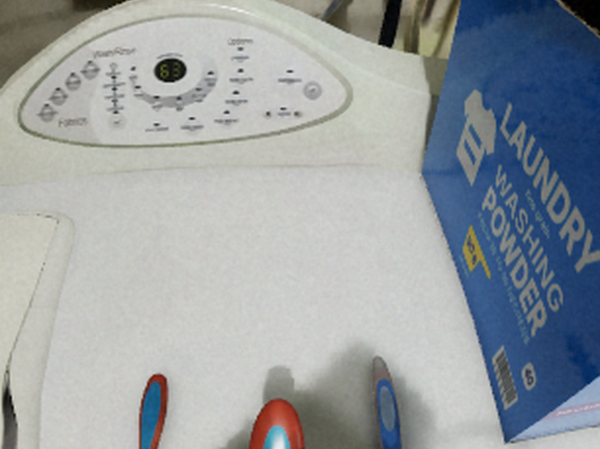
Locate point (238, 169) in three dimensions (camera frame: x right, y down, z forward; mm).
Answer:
(-64, -57, 462)

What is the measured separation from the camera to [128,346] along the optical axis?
32.1 cm

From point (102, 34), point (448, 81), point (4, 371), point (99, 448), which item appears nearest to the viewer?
point (99, 448)

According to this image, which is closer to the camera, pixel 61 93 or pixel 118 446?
pixel 118 446

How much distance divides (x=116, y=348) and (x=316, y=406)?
15.9cm

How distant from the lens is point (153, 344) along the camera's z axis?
0.323 meters

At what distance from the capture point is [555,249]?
0.230 metres

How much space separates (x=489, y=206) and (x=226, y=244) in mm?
222

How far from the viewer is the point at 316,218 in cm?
41.8

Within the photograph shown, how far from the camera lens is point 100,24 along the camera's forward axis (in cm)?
39.1

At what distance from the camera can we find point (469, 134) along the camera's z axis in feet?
1.103

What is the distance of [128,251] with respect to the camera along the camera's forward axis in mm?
384

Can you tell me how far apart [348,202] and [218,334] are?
182 mm

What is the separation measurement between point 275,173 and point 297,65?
0.367 ft

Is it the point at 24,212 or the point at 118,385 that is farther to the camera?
the point at 24,212

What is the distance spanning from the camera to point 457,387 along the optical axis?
0.308 m

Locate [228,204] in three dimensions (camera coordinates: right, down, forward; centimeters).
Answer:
(-6.8, -1.9, 42.7)

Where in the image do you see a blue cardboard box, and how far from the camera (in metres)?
(565, 153), 0.215 metres
